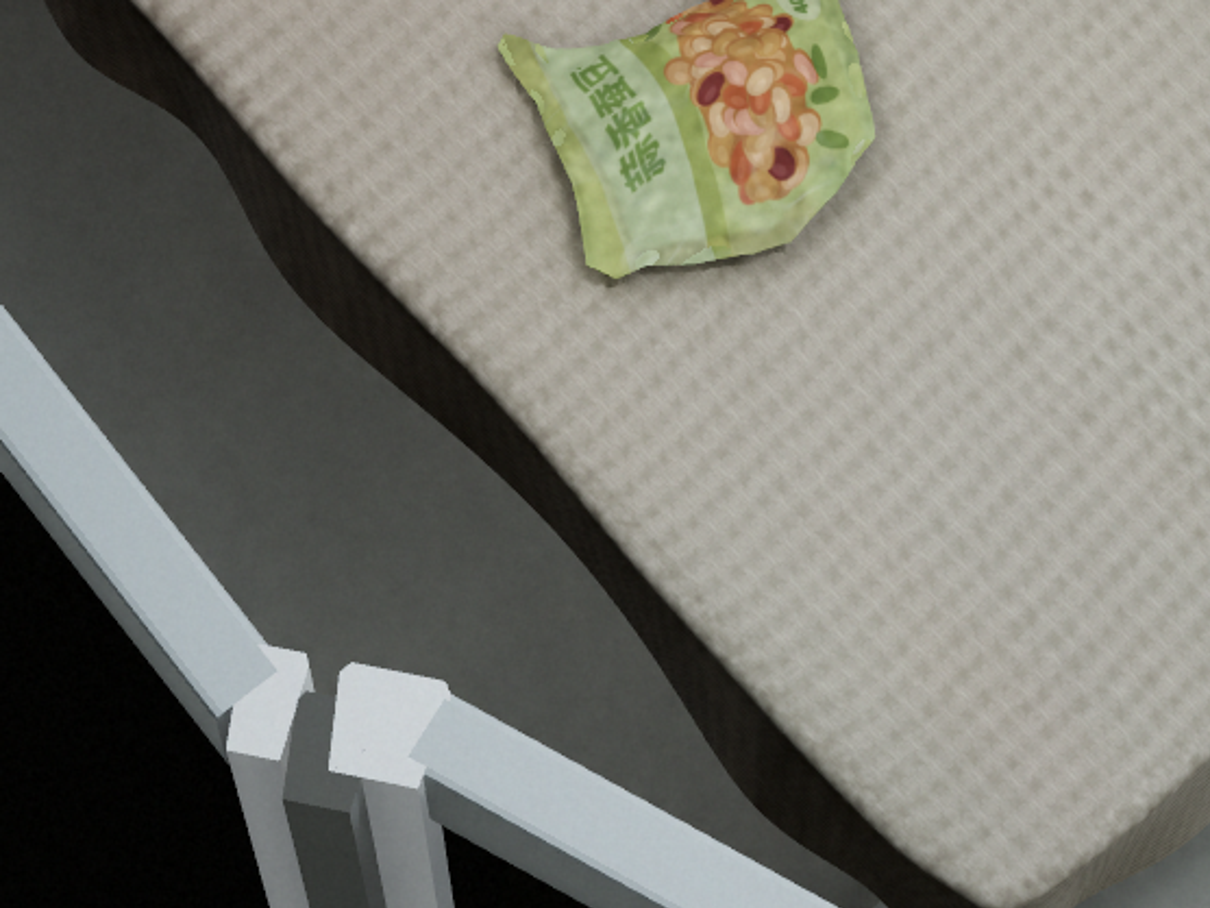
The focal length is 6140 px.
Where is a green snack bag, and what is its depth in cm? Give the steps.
Pixel: (760, 123)
Edge pixels: (559, 156), (868, 100)
Size in the image = √((868 − 559)² + (156 − 100)²) = 314 px
Actual size ≈ 10.6 cm
Distance = focal length × actual size ÷ size in the image = 6140 × 10.6 ÷ 314 = 207.3 cm
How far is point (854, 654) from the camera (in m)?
2.02
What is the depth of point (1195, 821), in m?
2.14
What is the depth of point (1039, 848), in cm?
200.7
